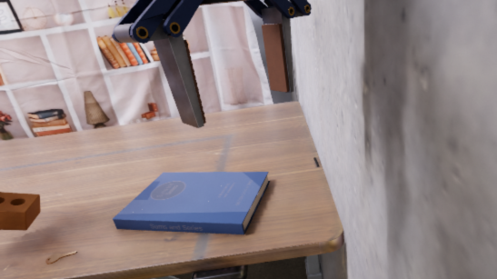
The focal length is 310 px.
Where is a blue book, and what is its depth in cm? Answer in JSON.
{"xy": [240, 191], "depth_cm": 58.0}
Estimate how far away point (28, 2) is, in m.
0.975
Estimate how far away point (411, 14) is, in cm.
16.9
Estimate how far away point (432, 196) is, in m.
0.169
